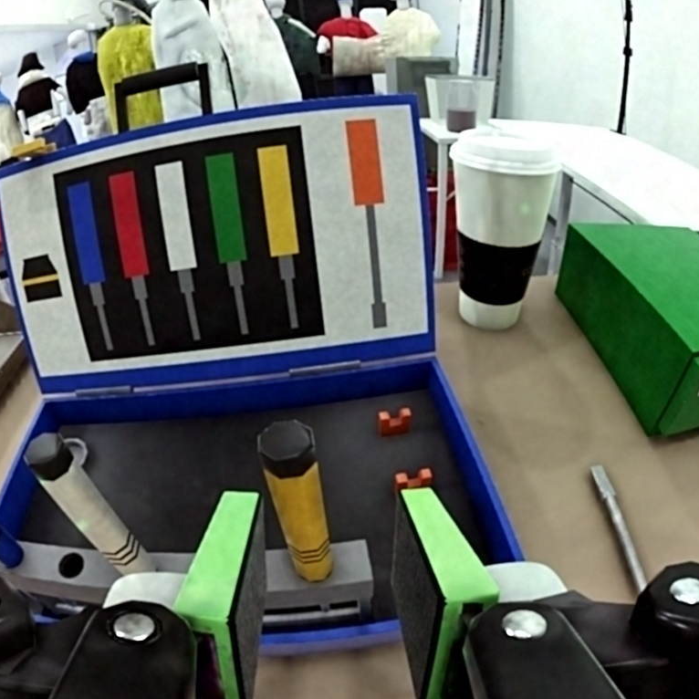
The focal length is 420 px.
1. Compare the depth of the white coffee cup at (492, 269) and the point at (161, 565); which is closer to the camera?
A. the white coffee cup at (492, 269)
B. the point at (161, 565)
B. the point at (161, 565)
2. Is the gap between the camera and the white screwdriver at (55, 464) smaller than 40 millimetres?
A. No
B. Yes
A. No
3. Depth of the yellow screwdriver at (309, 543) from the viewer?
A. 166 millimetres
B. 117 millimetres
B. 117 millimetres
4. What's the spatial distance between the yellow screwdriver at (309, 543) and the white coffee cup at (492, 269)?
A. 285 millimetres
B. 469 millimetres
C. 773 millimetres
A. 285 millimetres
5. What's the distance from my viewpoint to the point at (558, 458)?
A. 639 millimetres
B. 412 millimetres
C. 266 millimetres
C. 266 millimetres
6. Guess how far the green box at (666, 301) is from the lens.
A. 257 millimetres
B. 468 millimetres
A. 257 millimetres
